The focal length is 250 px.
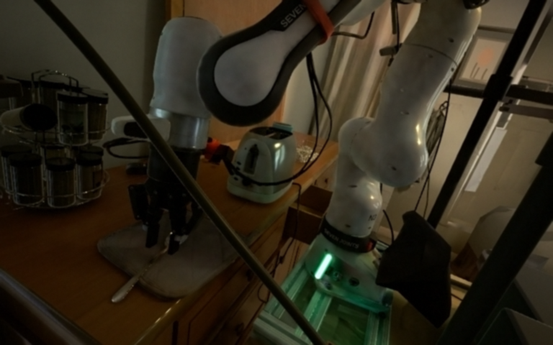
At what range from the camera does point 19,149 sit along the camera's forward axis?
48.4 cm

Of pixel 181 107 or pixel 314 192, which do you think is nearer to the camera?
pixel 181 107

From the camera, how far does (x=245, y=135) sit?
70.7 centimetres

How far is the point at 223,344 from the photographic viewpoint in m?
0.721

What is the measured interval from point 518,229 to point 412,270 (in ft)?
0.784

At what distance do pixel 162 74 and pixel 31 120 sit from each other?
25.6 centimetres

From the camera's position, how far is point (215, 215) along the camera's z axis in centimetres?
10.3

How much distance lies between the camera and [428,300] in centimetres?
52.6

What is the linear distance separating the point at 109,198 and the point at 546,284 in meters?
0.988

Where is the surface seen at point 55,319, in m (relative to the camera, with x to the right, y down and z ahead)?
(-0.283, 0.189, 0.323)

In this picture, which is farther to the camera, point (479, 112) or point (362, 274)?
point (479, 112)

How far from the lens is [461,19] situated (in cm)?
42.3

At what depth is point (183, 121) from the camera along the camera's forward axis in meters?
0.351

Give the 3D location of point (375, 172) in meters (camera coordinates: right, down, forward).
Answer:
(0.180, -0.001, 0.459)

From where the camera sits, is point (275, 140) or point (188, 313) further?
point (275, 140)

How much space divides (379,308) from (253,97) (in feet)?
1.768

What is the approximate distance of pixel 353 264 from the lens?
1.854 ft
